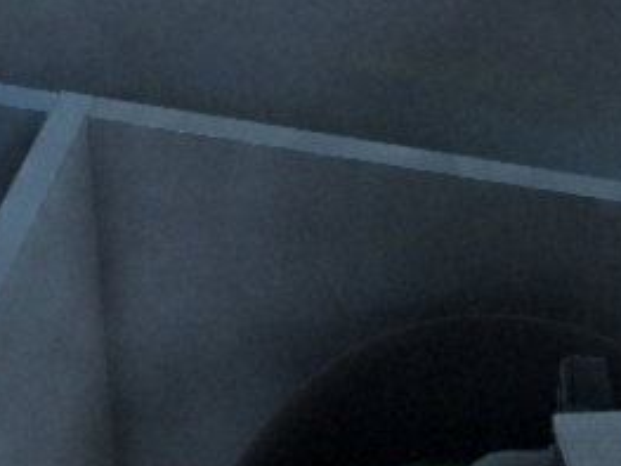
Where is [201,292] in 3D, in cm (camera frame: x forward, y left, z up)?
(34.1, 3.1, -1.8)

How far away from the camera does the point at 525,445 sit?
0.256m

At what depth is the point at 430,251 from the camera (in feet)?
1.038

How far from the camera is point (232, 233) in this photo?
1.059ft

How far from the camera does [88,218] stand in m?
0.320

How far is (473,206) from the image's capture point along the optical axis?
0.303 meters

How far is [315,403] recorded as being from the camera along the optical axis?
29.6cm

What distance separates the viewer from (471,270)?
12.55 inches

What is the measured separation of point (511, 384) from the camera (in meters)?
0.273

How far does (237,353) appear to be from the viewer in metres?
0.357

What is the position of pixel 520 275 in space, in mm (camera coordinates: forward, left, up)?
(317, -60, -12)

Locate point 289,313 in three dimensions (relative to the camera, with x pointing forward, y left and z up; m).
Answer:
(0.341, 0.006, -0.024)
